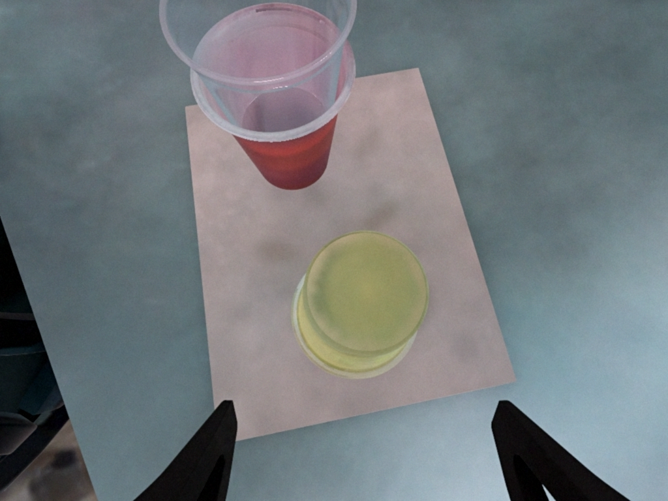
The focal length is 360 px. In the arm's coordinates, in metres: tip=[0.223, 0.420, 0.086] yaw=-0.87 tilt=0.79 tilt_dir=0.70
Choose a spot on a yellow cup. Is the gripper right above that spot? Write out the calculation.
Yellow cup: at (341, 316)
Where the gripper would land: (353, 386)
Error right in the image ≈ -0.008 m
Error up in the image ≈ 0.032 m
Image right, in the arm's axes = (cos(yaw), sin(yaw)) = (cos(-0.87), sin(-0.87)) = (0.645, -0.764)
Image up, in the arm's axes = (-sin(yaw), cos(yaw)) = (0.764, 0.645)
Move = error right × image right + error up × image up = -0.008 × (0.645, -0.764) + 0.032 × (0.764, 0.645) = (0.019, 0.027) m
New position = tip + move = (0.223, 0.420) + (0.019, 0.027) = (0.242, 0.447) m
Length of the move = √(0.019² + 0.027²) = 0.033 m
Lined up (within 0.02 m)? 0.033 ≥ 0.02, so no
